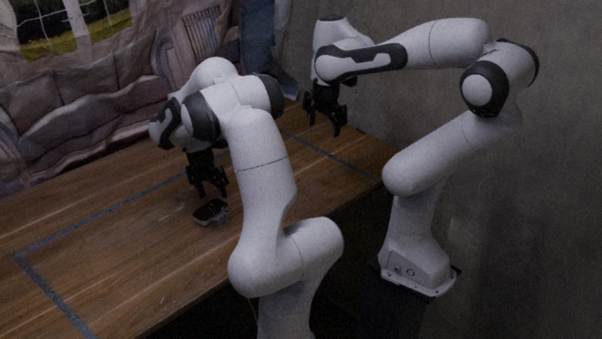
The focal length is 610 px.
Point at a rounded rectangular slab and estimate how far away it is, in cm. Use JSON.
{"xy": [202, 220], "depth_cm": 179.8}
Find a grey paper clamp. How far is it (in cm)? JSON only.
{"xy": [222, 220], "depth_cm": 181.5}
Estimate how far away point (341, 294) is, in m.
2.784
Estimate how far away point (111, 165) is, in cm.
206.1
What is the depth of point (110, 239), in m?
1.747
